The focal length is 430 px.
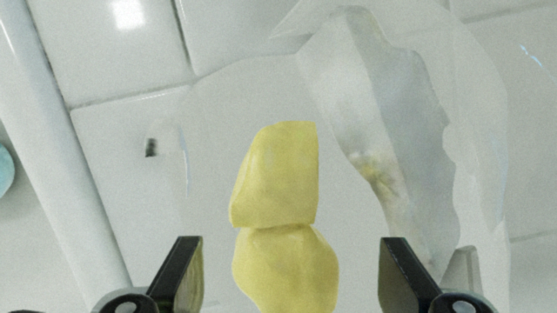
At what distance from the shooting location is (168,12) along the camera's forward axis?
0.582 ft

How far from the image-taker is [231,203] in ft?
0.577

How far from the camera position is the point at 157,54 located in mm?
182

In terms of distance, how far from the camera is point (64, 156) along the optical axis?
18.9 cm

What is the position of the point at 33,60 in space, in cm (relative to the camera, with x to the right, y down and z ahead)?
(-10.0, -3.9, 17.8)

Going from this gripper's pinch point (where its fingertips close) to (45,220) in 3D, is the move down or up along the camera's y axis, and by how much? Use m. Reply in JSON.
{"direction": "down", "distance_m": 0.029}

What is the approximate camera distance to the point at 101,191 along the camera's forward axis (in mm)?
199

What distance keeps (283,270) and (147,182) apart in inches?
2.92

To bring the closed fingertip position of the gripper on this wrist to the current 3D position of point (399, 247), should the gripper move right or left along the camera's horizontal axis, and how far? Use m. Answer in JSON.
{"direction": "right", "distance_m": 0.031}

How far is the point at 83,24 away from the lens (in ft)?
0.581

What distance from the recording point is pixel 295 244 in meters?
0.177

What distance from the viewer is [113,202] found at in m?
0.200

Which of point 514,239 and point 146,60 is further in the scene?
point 514,239

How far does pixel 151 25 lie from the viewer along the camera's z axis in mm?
178

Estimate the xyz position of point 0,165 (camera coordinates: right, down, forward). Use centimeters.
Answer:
(-23.6, 0.8, 36.8)

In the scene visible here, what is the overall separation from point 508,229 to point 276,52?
0.474 ft

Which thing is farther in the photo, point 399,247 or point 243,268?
point 243,268

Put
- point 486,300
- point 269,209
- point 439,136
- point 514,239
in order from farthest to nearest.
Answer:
1. point 514,239
2. point 439,136
3. point 269,209
4. point 486,300

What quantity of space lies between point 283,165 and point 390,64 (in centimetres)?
6.1

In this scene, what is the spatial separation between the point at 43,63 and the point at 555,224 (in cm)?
25.0

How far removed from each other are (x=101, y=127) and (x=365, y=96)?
0.115m

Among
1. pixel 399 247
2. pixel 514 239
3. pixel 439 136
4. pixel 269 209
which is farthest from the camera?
pixel 514 239

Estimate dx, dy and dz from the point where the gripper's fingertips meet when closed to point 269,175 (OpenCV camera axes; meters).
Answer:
(-0.007, -0.025, 0.027)

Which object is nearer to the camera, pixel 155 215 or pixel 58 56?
pixel 58 56

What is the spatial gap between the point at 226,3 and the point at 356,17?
0.053m

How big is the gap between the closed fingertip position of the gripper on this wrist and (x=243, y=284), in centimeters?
5.6

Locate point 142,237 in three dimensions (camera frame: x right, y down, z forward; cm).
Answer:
(-6.5, 3.9, 20.7)
